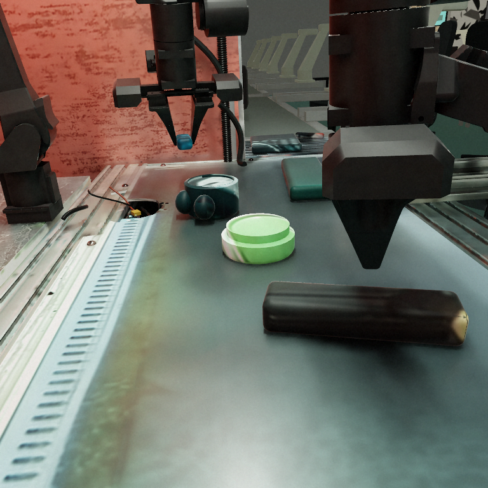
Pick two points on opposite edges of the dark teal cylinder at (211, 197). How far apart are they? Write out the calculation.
Actual size ≈ 8.6 cm
Edges: (176, 197), (238, 197)
Apparent size = 238 - 176 = 62 px
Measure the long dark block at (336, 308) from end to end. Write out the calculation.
Actual size ≈ 15.1 cm
Edges: (263, 303), (468, 319)
Apparent size = √((468 - 263)² + (319 - 303)²) = 206 px
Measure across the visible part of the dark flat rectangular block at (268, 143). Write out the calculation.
Actual size ≈ 11.5 cm
Edges: (251, 145), (299, 141)
Apparent size = √((299 - 251)² + (145 - 141)²) = 48 px
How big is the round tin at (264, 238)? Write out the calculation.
Actual size ≈ 8.1 cm
Edges: (221, 238), (294, 238)
Apparent size = 294 - 221 = 73 px
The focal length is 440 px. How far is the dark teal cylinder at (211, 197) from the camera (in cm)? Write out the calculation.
Depth = focal length × actual size / apparent size = 440 × 8.6 / 62 = 61.0 cm
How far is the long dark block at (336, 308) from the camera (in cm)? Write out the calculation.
Depth = focal length × actual size / apparent size = 440 × 15.1 / 206 = 32.3 cm
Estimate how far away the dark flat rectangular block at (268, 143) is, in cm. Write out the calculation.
Depth = focal length × actual size / apparent size = 440 × 11.5 / 48 = 105.4 cm
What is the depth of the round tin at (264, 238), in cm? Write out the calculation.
Depth = focal length × actual size / apparent size = 440 × 8.1 / 73 = 48.8 cm
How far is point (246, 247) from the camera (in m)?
0.466
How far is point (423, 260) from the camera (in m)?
0.469
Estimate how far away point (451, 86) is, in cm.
24.8
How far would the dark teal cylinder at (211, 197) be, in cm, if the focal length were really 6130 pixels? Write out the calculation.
Depth = focal length × actual size / apparent size = 6130 × 8.6 / 62 = 850.3 cm
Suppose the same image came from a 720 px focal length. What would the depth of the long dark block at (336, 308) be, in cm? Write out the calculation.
Depth = focal length × actual size / apparent size = 720 × 15.1 / 206 = 52.8 cm
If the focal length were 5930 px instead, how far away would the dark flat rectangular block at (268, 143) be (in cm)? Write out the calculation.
Depth = focal length × actual size / apparent size = 5930 × 11.5 / 48 = 1420.7 cm
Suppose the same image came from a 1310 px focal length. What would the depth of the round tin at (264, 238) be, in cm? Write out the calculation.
Depth = focal length × actual size / apparent size = 1310 × 8.1 / 73 = 145.4 cm
